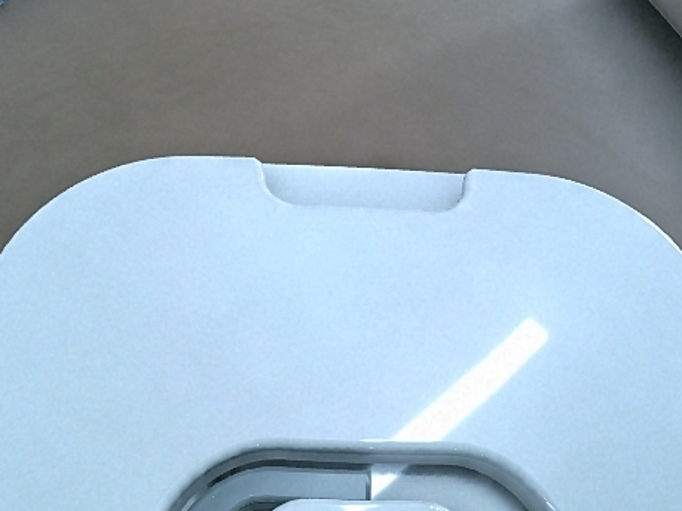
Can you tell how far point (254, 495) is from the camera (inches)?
Close to 4.7 in.
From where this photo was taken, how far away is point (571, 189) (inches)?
Looks like 7.2 in.
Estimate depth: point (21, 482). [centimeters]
I'd estimate 11.3 cm.
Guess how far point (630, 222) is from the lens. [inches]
I'd estimate 6.9 in.
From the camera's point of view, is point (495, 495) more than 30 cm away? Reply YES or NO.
NO
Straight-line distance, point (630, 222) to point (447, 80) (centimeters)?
Looks like 11.0 cm.
